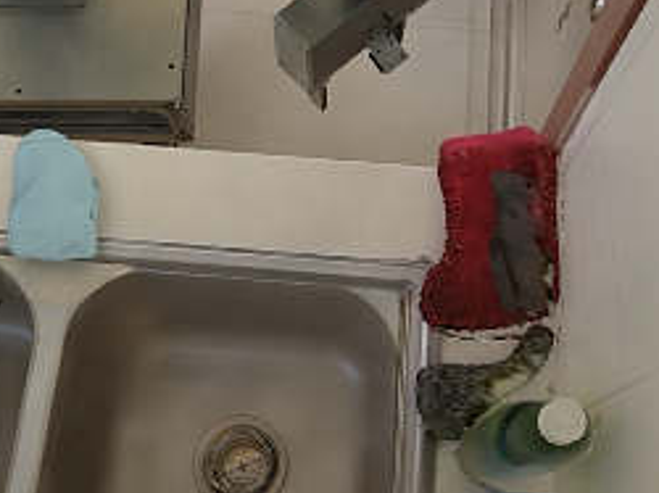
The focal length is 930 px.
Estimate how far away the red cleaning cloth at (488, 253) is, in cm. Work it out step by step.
Physical span: about 21.2 cm
Edge pixels: (488, 132), (488, 328)
Span in pixels = 328 - 132 = 196 px
Distance from the camera = focal length * physical span / span in pixels = 930 * 21.2 / 196 = 100.6 cm
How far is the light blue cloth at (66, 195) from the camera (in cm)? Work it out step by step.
Physical span: about 9.2 cm
Edge pixels: (13, 193), (99, 197)
Span in pixels = sqrt((99 - 13)^2 + (197 - 193)^2) = 86 px
Distance from the camera = focal length * physical span / span in pixels = 930 * 9.2 / 86 = 99.5 cm
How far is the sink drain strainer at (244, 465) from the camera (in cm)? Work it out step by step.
Physical span: about 8.2 cm
Edge pixels: (205, 465), (273, 465)
Span in pixels = 273 - 205 = 68 px
Distance from the camera = focal length * physical span / span in pixels = 930 * 8.2 / 68 = 112.1 cm
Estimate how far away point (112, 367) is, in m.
1.080
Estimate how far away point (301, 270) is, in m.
0.955
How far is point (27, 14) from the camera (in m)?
1.539
